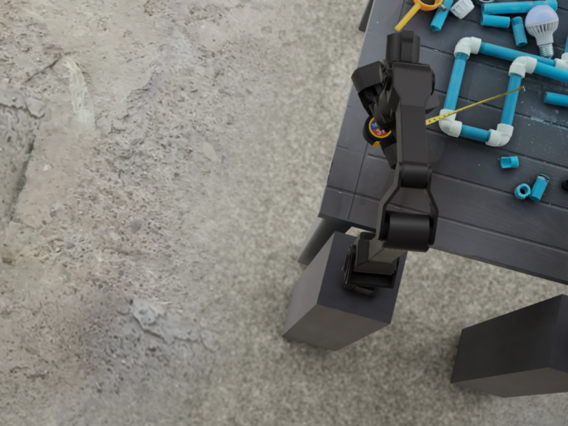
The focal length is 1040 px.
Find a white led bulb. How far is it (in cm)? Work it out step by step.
Pixel: (548, 19)
Opposite edges: (526, 28), (552, 32)
Size in pixels = sqrt((552 - 526)**2 + (32 - 28)**2) = 26 px
True size ~ 5.1 cm
Distance from the camera = focal length * true size / size in pixels = 1040 * 5.1 / 26 = 204.0 cm
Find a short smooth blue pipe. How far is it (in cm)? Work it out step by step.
Pixel: (498, 20)
Opposite edges: (480, 19), (509, 22)
Size in pixels = sqrt((509 - 480)**2 + (22 - 19)**2) = 29 px
True size ~ 5.5 cm
Distance from the camera = focal length * true size / size in pixels = 1040 * 5.5 / 29 = 197.2 cm
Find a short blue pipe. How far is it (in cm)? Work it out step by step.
Pixel: (517, 34)
Opposite edges: (515, 16), (522, 45)
Size in pixels = sqrt((522 - 515)**2 + (45 - 16)**2) = 30 px
True size ~ 5.6 cm
Distance from the camera = focal length * true size / size in pixels = 1040 * 5.6 / 30 = 194.1 cm
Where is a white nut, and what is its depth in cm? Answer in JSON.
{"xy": [466, 8], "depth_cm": 198.1}
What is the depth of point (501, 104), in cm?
199.0
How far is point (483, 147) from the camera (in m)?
1.969
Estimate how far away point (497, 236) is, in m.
1.937
